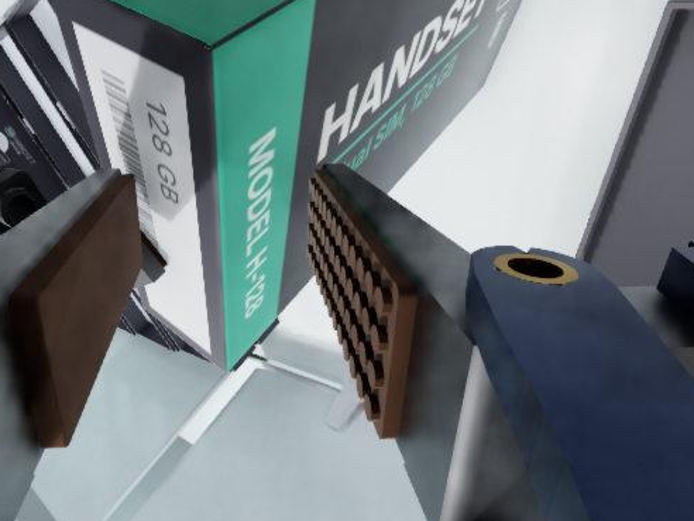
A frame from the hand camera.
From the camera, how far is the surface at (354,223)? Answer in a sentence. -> Judging by eye, the surface at (354,223) is 0.068 m from the camera.
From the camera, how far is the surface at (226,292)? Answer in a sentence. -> Judging by eye, the surface at (226,292) is 0.108 m from the camera.
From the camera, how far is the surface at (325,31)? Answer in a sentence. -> Judging by eye, the surface at (325,31) is 0.085 m from the camera.
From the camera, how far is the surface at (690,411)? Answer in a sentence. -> Judging by eye, the surface at (690,411) is 0.029 m from the camera.
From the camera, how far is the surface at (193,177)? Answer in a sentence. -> Judging by eye, the surface at (193,177) is 0.082 m from the camera.
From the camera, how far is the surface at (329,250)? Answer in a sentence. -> Judging by eye, the surface at (329,250) is 0.079 m from the camera.
